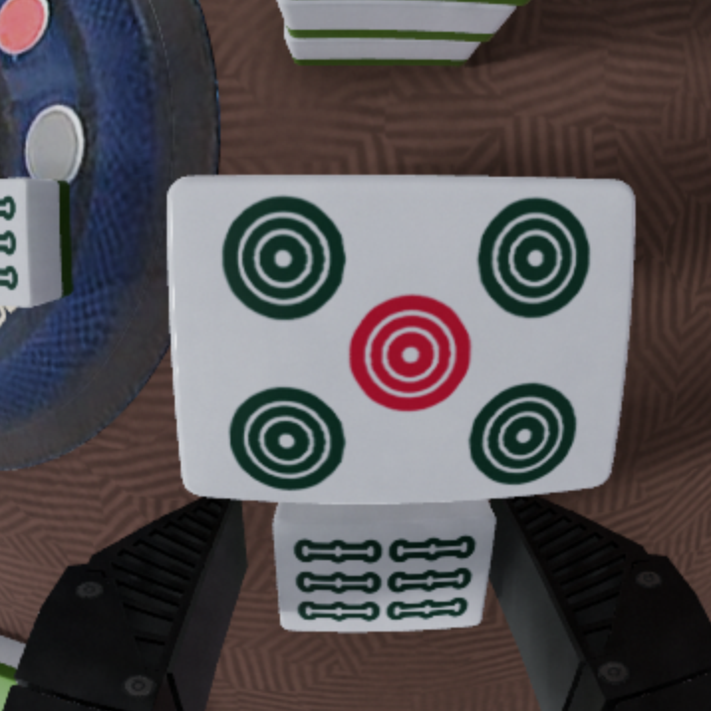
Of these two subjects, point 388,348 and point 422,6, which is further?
point 422,6

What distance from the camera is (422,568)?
0.120 m

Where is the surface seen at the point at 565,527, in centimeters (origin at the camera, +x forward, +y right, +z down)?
(11.7, 4.8, 4.2)

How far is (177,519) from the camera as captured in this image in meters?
0.122

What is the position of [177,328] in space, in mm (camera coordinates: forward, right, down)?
(53, -18, -2)

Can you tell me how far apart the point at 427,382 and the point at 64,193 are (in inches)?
5.34

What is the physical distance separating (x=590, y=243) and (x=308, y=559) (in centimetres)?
9.6

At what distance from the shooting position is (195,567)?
10.5 cm

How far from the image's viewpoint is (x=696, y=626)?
0.079 m

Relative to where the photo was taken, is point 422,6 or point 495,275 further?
point 422,6

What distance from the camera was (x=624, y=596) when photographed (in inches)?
3.59

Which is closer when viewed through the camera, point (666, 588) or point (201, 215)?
point (201, 215)

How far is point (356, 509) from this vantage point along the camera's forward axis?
0.122m

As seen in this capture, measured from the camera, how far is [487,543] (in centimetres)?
11.9

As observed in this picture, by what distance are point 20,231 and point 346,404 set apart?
11.7 centimetres

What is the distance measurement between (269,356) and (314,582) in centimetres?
8.6

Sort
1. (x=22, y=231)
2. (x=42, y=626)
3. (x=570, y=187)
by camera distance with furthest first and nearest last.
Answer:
1. (x=22, y=231)
2. (x=42, y=626)
3. (x=570, y=187)

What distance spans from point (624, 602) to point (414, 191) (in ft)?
0.292

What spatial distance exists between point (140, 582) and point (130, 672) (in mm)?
24

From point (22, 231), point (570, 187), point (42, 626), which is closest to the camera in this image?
point (570, 187)

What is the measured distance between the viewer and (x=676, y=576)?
3.68 inches

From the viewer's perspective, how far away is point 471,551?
0.391 feet

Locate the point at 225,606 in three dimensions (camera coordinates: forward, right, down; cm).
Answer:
(11.8, -3.0, 6.1)
